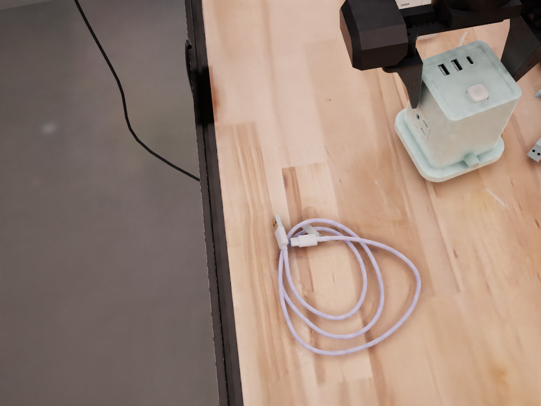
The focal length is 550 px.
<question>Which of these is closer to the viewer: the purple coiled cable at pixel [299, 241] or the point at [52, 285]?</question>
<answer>The purple coiled cable at pixel [299, 241]</answer>
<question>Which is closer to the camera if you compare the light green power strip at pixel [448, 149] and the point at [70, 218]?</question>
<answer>The light green power strip at pixel [448, 149]</answer>
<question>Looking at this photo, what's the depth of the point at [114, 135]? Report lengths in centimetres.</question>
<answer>162.6 centimetres</answer>
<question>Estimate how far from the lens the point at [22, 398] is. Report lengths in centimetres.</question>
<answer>130.8 centimetres</answer>
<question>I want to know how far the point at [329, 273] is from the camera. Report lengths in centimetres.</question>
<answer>49.5 centimetres</answer>
